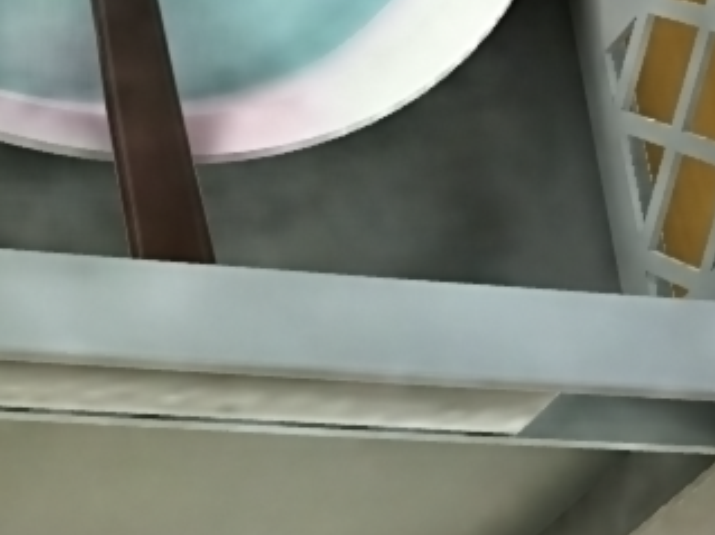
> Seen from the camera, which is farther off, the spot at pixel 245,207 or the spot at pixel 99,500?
spot at pixel 245,207
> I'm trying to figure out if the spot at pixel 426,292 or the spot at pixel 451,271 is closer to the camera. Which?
spot at pixel 426,292
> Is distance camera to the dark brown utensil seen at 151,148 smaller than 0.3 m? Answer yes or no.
No.
